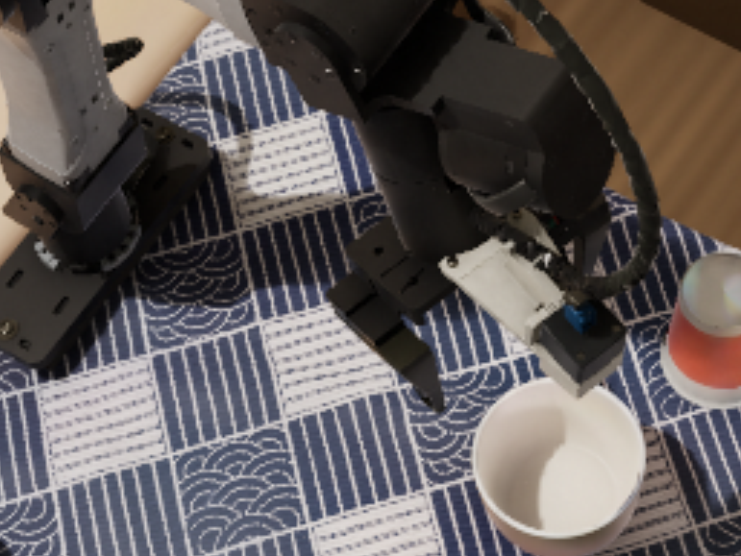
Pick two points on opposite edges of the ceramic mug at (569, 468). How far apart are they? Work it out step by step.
Physical size ≈ 10.4 cm
Edges: (472, 468), (645, 468)
Size in the image = 645 - 472 = 173 px
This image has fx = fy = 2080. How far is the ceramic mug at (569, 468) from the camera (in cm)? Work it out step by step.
Depth = focal length · physical size / size in the image = 2080 · 10.4 / 173 = 125.0 cm
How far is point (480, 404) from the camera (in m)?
1.341
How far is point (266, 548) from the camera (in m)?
1.307
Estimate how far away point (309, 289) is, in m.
1.401
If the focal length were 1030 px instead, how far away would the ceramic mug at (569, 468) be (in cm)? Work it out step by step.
Depth = focal length · physical size / size in the image = 1030 · 10.4 / 173 = 61.9 cm
